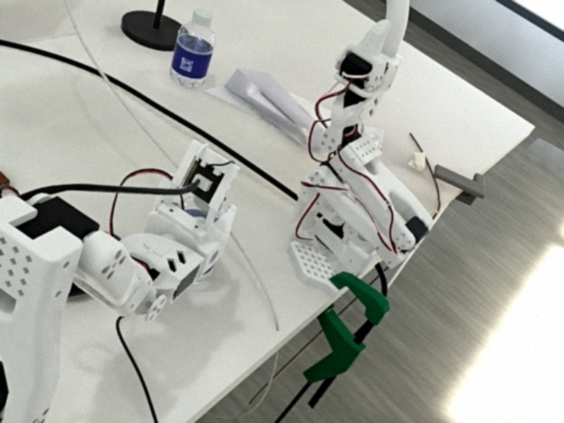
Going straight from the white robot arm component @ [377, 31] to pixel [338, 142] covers 12.3 cm.
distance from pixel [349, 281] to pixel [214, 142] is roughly 28.4 cm
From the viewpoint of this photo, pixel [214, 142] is 79.2 cm away.
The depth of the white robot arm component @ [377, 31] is 54.7 cm.
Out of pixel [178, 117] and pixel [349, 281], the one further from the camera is pixel [178, 117].
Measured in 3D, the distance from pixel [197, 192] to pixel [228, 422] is 96.7 cm.
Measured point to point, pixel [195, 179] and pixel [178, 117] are 36.1 cm apart.
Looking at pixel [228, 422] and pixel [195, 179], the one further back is pixel [228, 422].
